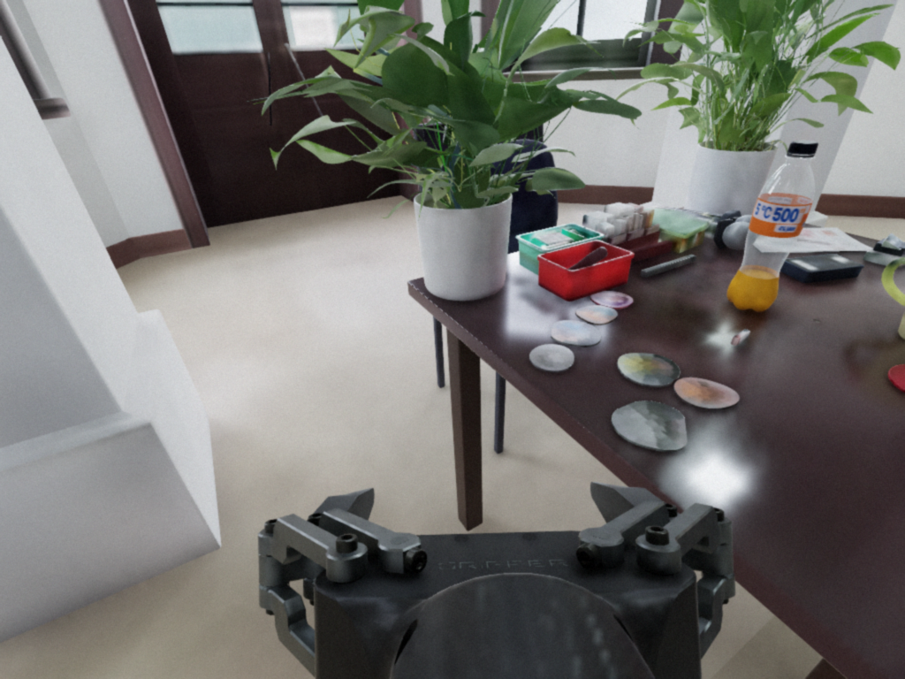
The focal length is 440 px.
how far should the hand go to the side and up or down to be in front of the oval coaster seen at (x=721, y=399)
30 centimetres to the right, then 1 centimetre up
State the lateral offset of the grey round coaster seen at (x=642, y=423) with respect to the gripper tips.
19 centimetres to the right
What translation, sideways and vertical only, points the jaws at point (x=749, y=567)?
22 centimetres to the right, then 11 centimetres down
Which side would I find point (x=777, y=461) on relative to my fingers, left or right?
right
Using the camera on the wrist, should the hand be nudged up or down to point right at point (x=796, y=514)?
down
